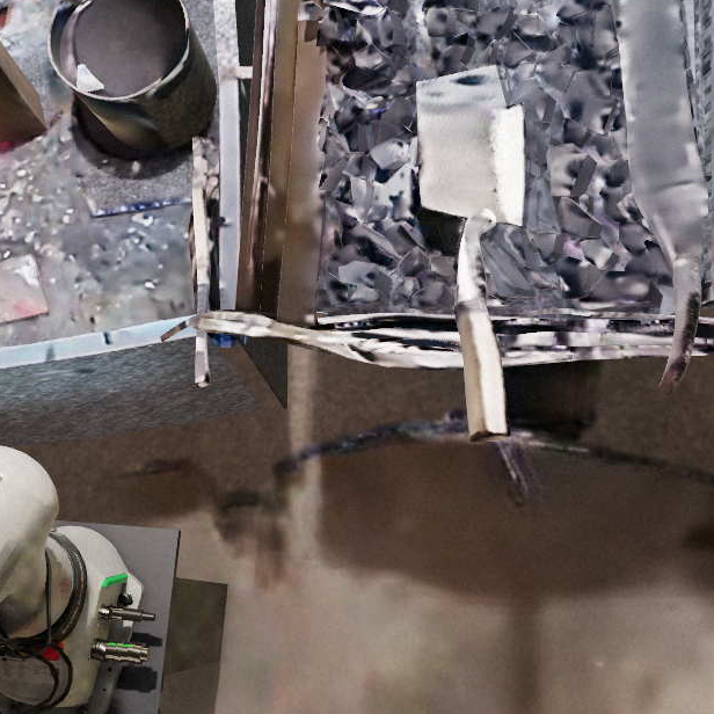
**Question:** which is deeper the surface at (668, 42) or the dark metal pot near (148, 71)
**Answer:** the dark metal pot near (148, 71)

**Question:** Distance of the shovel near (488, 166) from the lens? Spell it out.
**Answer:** one hundred eighteen centimetres

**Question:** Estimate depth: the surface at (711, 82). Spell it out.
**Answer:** one hundred thirteen centimetres

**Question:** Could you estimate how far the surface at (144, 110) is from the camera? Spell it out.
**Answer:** one hundred thirty-five centimetres

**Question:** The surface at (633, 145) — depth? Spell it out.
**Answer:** one hundred fifteen centimetres

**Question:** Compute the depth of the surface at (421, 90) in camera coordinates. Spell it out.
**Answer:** one hundred seventeen centimetres

